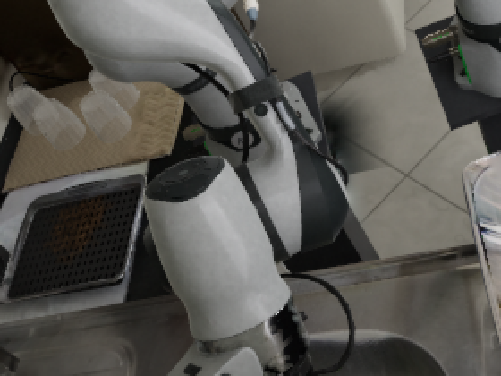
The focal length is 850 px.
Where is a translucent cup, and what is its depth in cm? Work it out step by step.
Position in the image: (50, 110)
Edges: (37, 104), (76, 144)
Apparent span = √((76 − 37)² + (144 − 104)²) = 56 px
Physical span ≈ 11.1 cm
Depth = focal length × physical span / apparent span = 850 × 11.1 / 56 = 168.5 cm
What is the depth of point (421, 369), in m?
1.112
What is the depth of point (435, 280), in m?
1.126
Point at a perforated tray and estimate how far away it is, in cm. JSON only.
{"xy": [95, 192], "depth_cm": 162.3}
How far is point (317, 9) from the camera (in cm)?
262.3
